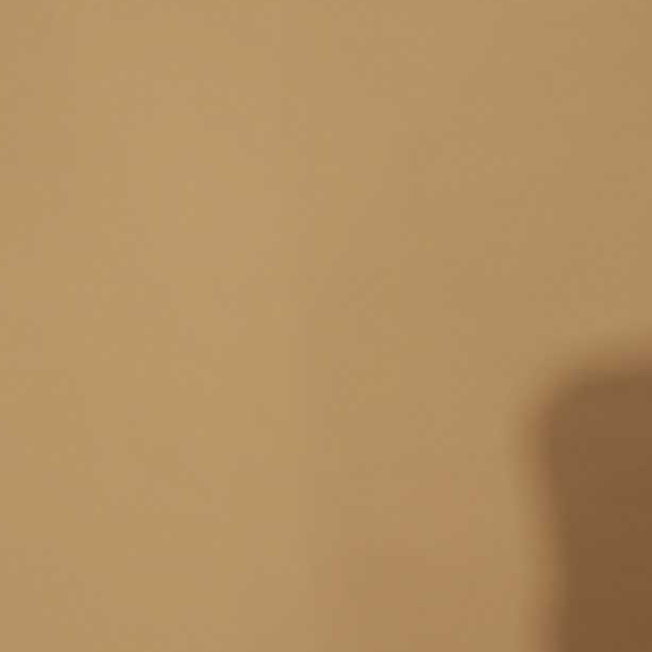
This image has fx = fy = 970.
What distance separates point (601, 452) from the camera? In mm, please. -> 103 millimetres
How far is it from point (97, 202) over to point (140, 446)? In mm, please. -> 29 millimetres
Check which of point (557, 264) and point (2, 546) is farther from the camera. -> point (2, 546)
What is the depth value of point (140, 446)? In mm, please. -> 116 millimetres
Distance from point (444, 133) to point (2, 546)? In mm, please. -> 75 millimetres
Quick check: how far is point (646, 143) from point (601, 452)? In mm, please. -> 32 millimetres
Let me know the depth of point (444, 133). In mm, please. -> 102 millimetres
At what distance from the camera does point (646, 143) appear? In mm, please. -> 97 millimetres
